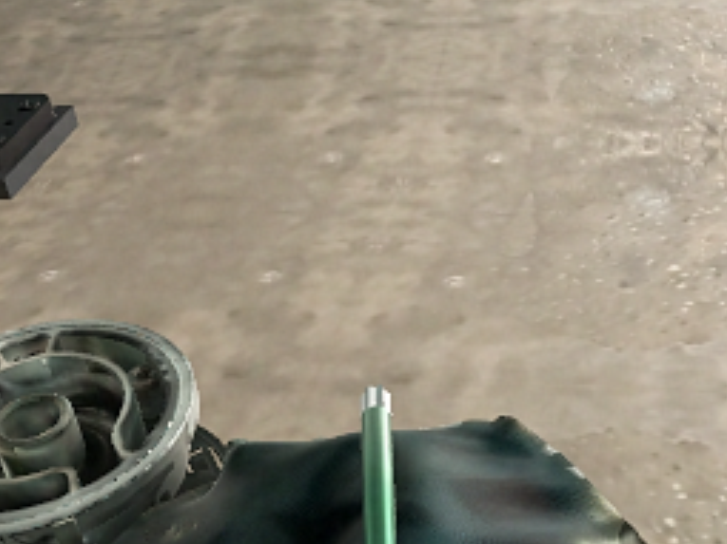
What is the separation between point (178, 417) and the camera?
398 mm

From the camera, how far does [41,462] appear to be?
40.3cm

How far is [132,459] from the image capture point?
383 millimetres

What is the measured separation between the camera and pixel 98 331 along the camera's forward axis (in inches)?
17.53
